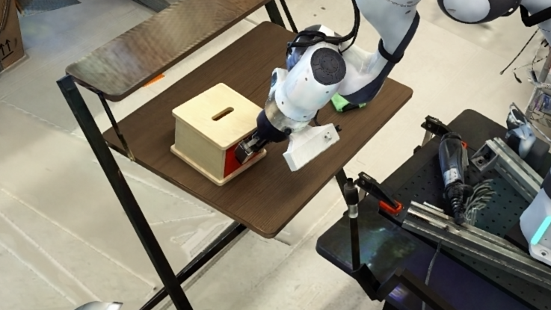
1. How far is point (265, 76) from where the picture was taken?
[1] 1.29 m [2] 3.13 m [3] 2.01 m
[3] 2.01 m
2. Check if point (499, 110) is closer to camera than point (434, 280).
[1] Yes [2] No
[2] No
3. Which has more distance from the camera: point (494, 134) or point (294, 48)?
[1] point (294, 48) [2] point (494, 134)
[2] point (494, 134)
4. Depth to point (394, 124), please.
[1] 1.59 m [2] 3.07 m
[2] 3.07 m
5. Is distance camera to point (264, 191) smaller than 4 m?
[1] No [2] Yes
[2] Yes
